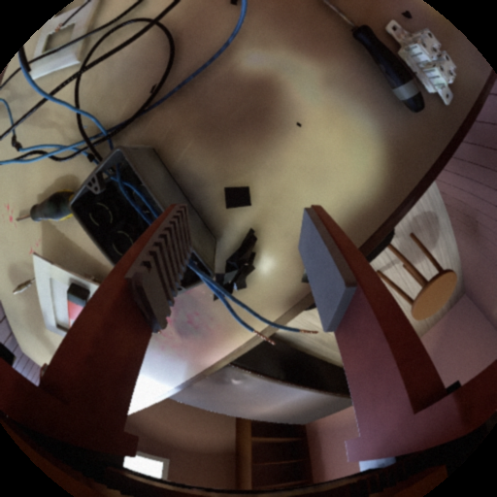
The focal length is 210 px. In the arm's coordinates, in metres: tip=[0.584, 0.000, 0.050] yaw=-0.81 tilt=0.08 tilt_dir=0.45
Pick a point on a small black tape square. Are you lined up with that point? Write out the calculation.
Small black tape square: pixel (231, 201)
Spot straight below the gripper: (244, 181)
Gap right in the image: about -0.010 m
Gap up in the image: about -0.015 m
Image right, in the arm's axes = (cos(yaw), sin(yaw)) = (cos(-0.81), sin(-0.81)) = (0.689, -0.724)
Image up, in the arm's axes = (-sin(yaw), cos(yaw)) = (0.724, 0.689)
Move = gap right * image right + gap up * image up = -0.010 * (0.689, -0.724) + (-0.015) * (0.724, 0.689) = (-0.018, -0.003) m
Target = tip + move = (0.584, 0.000) + (-0.018, -0.003) = (0.566, -0.003) m
Length of the move = sqrt((-0.018)^2 + (-0.003)^2) = 0.018 m
Lined up (within 0.02 m)? 0.018 < 0.02, so yes
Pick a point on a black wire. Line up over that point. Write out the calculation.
Black wire: pixel (163, 80)
Spot straight below the gripper: (244, 181)
Gap right in the image: about -0.059 m
Gap up in the image: about 0.084 m
Image right, in the arm's axes = (cos(yaw), sin(yaw)) = (cos(-0.81), sin(-0.81)) = (0.689, -0.724)
Image up, in the arm's axes = (-sin(yaw), cos(yaw)) = (0.724, 0.689)
Move = gap right * image right + gap up * image up = -0.059 * (0.689, -0.724) + 0.084 * (0.724, 0.689) = (0.020, 0.101) m
Target = tip + move = (0.584, 0.000) + (0.020, 0.101) = (0.604, 0.101) m
Length of the move = sqrt(0.020^2 + 0.101^2) = 0.103 m
Lined up to begin with (within 0.02 m)? 0.103 >= 0.02, so no
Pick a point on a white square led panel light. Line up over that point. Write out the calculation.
White square led panel light: pixel (52, 274)
Spot straight below the gripper: (244, 181)
Gap right in the image: about -0.208 m
Gap up in the image: about -0.071 m
Image right, in the arm's axes = (cos(yaw), sin(yaw)) = (cos(-0.81), sin(-0.81)) = (0.689, -0.724)
Image up, in the arm's axes = (-sin(yaw), cos(yaw)) = (0.724, 0.689)
Move = gap right * image right + gap up * image up = -0.208 * (0.689, -0.724) + (-0.071) * (0.724, 0.689) = (-0.195, 0.102) m
Target = tip + move = (0.584, 0.000) + (-0.195, 0.102) = (0.389, 0.102) m
Length of the move = sqrt((-0.195)^2 + 0.102^2) = 0.220 m
Lined up to begin with (within 0.02 m)? 0.220 >= 0.02, so no
